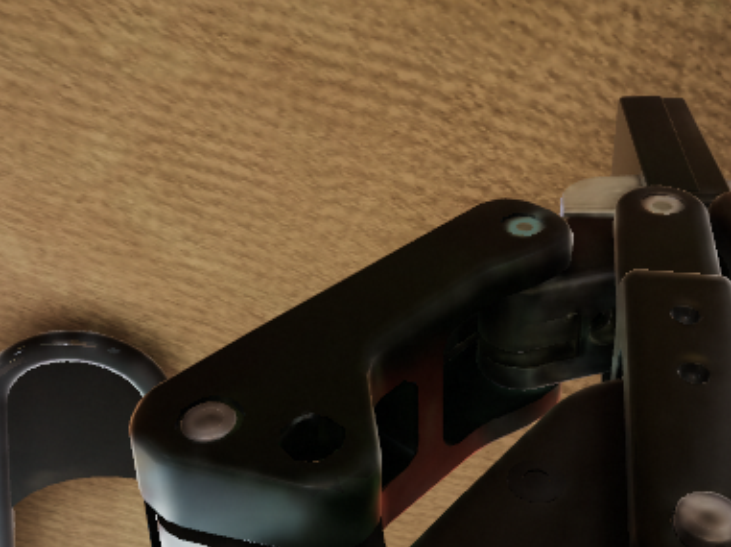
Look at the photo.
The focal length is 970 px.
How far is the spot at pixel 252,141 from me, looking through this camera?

0.202 m.

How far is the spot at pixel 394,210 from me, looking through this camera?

0.209 m.

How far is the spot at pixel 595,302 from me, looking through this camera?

0.122 m.

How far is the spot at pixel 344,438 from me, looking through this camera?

0.089 m.

